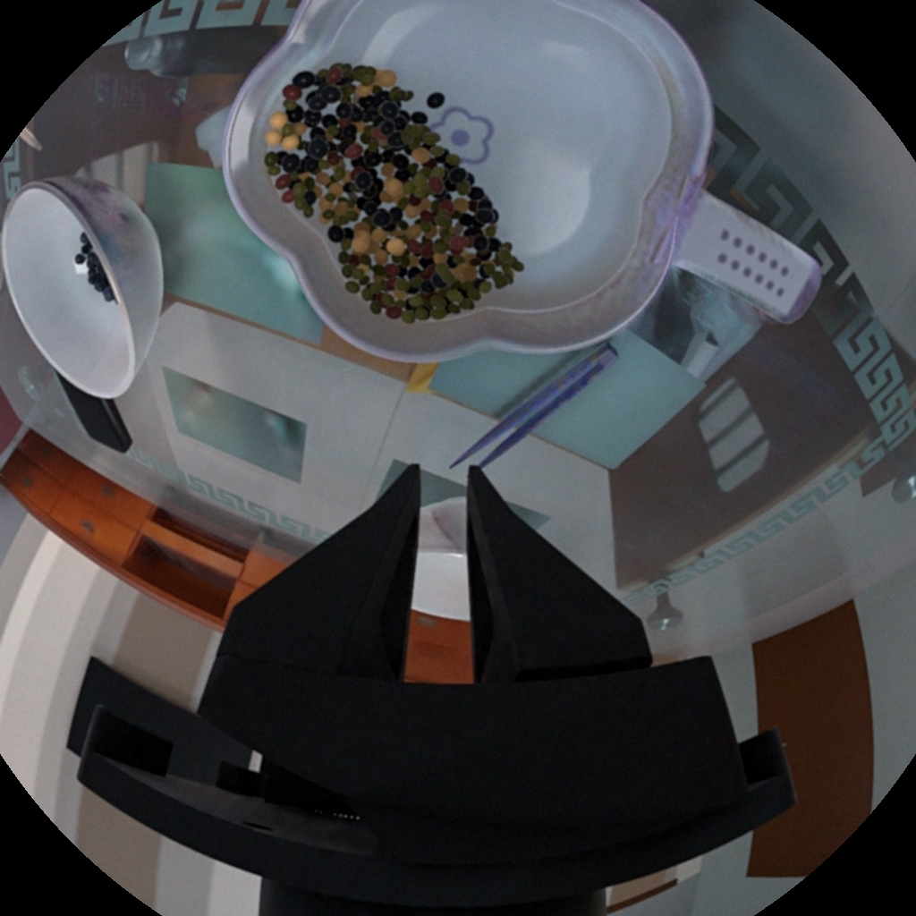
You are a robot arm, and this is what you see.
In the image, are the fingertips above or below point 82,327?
below
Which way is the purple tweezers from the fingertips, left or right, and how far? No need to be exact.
4 cm right
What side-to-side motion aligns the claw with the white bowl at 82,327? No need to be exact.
22 cm left
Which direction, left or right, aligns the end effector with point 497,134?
right
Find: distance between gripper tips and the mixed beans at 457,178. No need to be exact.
roughly 10 cm
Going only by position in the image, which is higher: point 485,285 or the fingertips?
point 485,285
